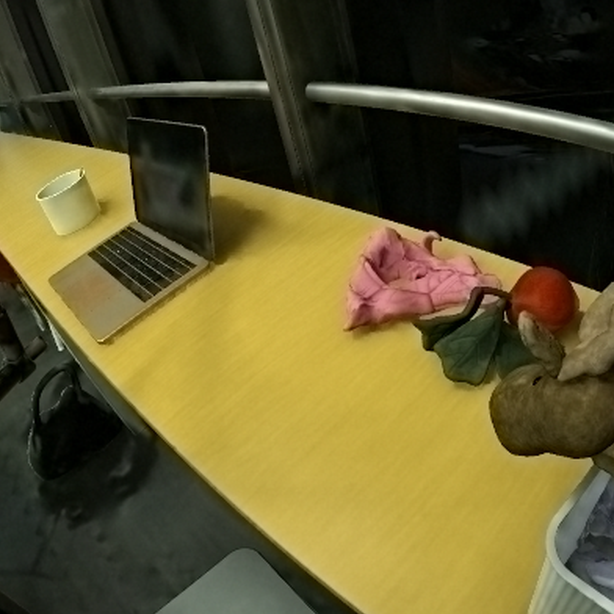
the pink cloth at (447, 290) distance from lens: 58.6 cm
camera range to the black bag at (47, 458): 144.4 cm
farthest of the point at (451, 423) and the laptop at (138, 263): the laptop at (138, 263)
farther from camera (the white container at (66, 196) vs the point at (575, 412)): the white container at (66, 196)
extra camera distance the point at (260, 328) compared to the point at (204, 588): 26.3 cm
